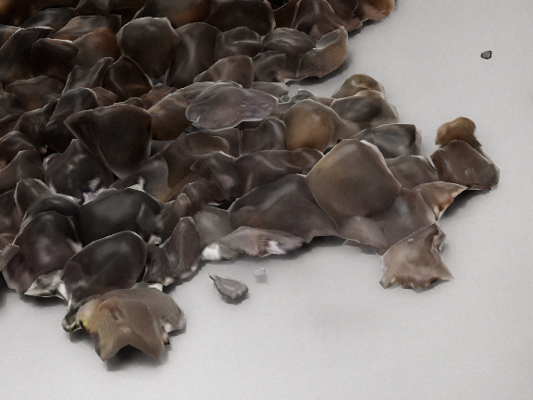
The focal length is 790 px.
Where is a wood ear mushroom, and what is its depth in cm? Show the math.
Location: (154, 312)
Edges: (89, 322), (184, 319)
Apparent size = sqrt((184 - 89)^2 + (322 - 319)^2) = 95 px
Real size ≈ 3.8 cm
Depth = focal length * real size / apparent size = 790 * 3.8 / 95 = 31.6 cm
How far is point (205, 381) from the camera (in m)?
0.31
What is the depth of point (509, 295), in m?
0.33
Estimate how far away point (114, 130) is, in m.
0.37
